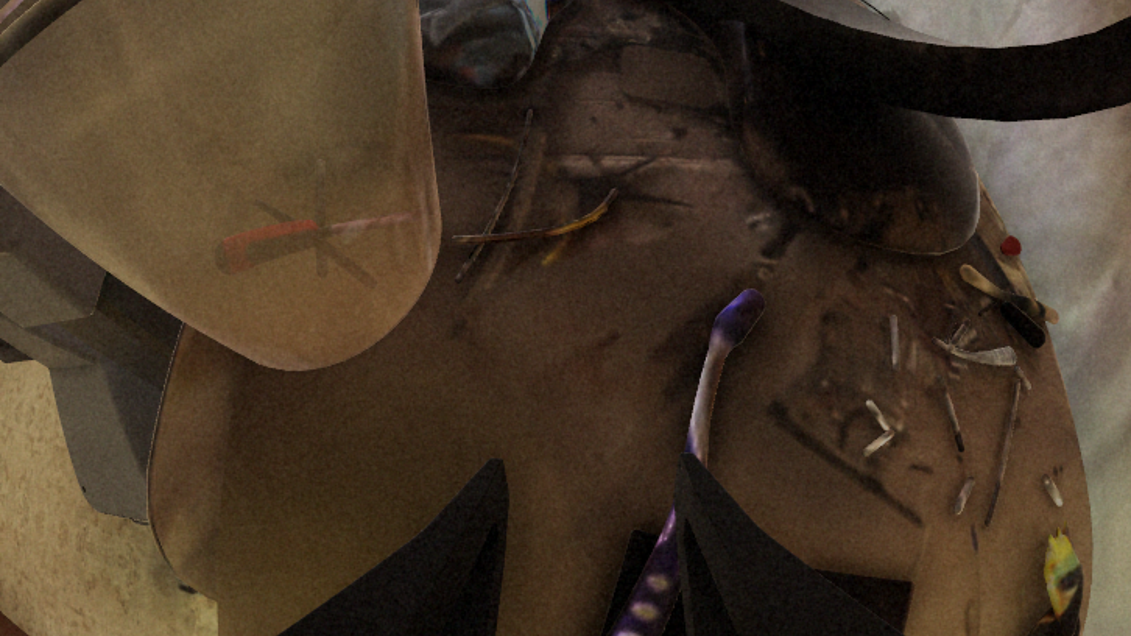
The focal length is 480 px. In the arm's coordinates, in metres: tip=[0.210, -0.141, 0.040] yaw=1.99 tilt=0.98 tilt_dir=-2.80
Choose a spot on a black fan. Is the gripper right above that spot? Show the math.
Black fan: pixel (870, 92)
Where the gripper would land: (575, 497)
Offset right in the image ~ 0.151 m
Offset up in the image ~ 0.186 m
Image right, in the arm's axes = (cos(yaw), sin(yaw)) = (cos(1.99), sin(1.99)) = (-0.407, 0.913)
Image up, in the arm's axes = (-sin(yaw), cos(yaw)) = (-0.913, -0.407)
Move = offset right * image right + offset up * image up = 0.151 * (-0.407, 0.913) + 0.186 * (-0.913, -0.407) = (-0.231, 0.062) m
Goal = tip + move = (0.210, -0.141) + (-0.231, 0.062) = (-0.021, -0.079) m
Length of the move = sqrt((-0.231)**2 + 0.062**2) = 0.239 m
Lined up (within 0.02 m)? 0.239 >= 0.02, so no
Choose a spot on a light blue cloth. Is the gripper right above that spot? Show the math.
Light blue cloth: pixel (460, 11)
Where the gripper would land: (575, 497)
Offset right in the image ~ -0.074 m
Offset up in the image ~ 0.238 m
Image right, in the arm's axes = (cos(yaw), sin(yaw)) = (cos(1.99), sin(1.99)) = (-0.407, 0.913)
Image up, in the arm's axes = (-sin(yaw), cos(yaw)) = (-0.913, -0.407)
Move = offset right * image right + offset up * image up = -0.074 * (-0.407, 0.913) + 0.238 * (-0.913, -0.407) = (-0.187, -0.164) m
Goal = tip + move = (0.210, -0.141) + (-0.187, -0.164) = (0.023, -0.305) m
Length of the move = sqrt((-0.187)**2 + (-0.164)**2) = 0.249 m
Lined up (within 0.02 m)? 0.249 >= 0.02, so no
